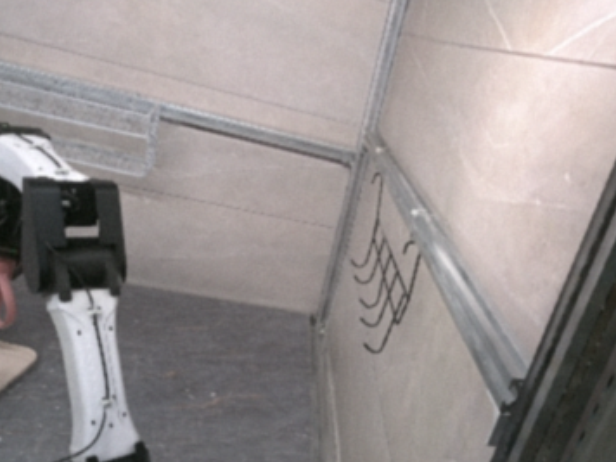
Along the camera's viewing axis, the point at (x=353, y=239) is 1.33 m out.
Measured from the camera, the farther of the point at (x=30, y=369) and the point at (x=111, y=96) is the point at (x=111, y=96).
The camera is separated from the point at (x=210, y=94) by 1.29 m.
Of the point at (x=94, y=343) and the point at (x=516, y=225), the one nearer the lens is the point at (x=516, y=225).
